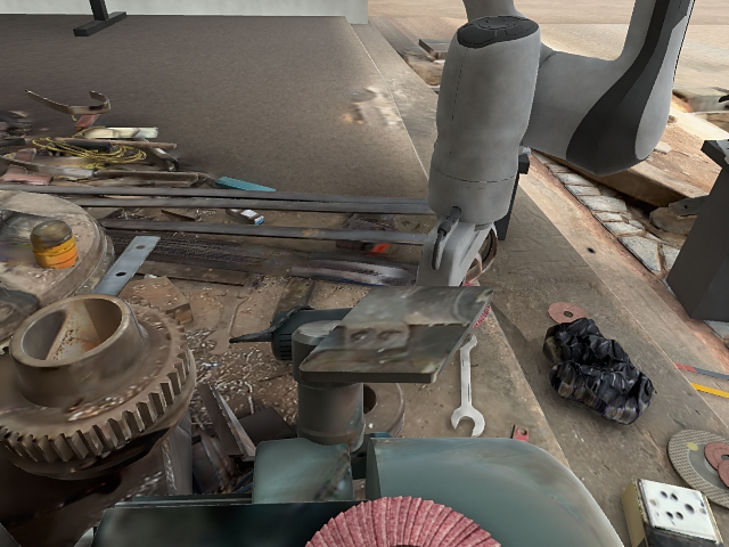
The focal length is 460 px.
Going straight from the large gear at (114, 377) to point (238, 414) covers 198 millimetres.
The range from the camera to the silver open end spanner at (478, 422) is 529 millimetres.
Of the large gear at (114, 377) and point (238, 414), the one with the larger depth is point (238, 414).
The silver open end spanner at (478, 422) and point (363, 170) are 728 millimetres apart.
